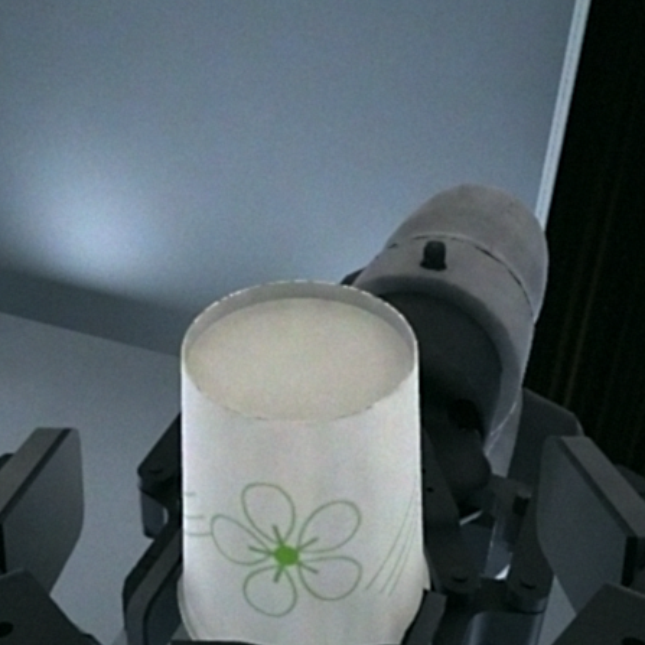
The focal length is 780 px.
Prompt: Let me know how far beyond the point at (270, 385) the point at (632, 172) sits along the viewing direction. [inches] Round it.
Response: 48 inches

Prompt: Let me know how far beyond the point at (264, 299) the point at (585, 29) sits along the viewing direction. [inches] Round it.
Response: 48 inches

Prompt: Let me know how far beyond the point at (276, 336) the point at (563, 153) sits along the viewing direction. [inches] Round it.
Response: 52 inches

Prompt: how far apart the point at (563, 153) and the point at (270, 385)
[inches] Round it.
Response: 57 inches

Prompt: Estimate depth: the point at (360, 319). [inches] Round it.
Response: 8 inches

